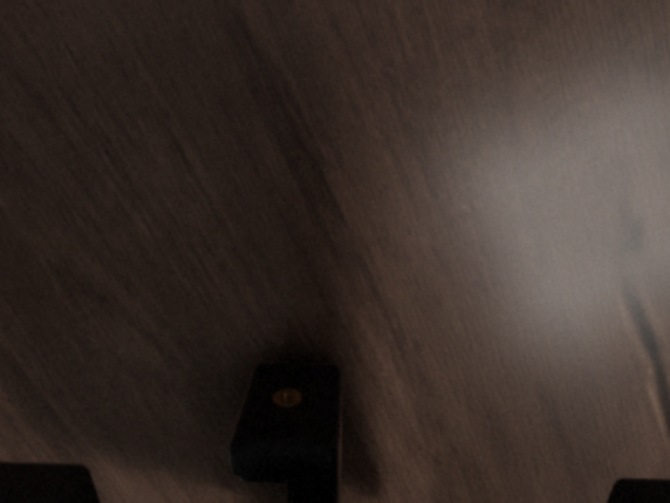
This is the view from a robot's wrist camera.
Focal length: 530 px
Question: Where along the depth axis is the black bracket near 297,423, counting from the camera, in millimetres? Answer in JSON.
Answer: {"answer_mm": 121}

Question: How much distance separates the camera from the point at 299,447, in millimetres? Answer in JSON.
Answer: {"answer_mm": 114}

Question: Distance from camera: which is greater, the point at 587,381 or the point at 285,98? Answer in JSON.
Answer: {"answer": "point at 587,381"}

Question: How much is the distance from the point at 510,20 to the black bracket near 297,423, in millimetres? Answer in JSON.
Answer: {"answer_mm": 101}

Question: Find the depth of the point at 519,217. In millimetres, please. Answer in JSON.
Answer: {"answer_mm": 130}

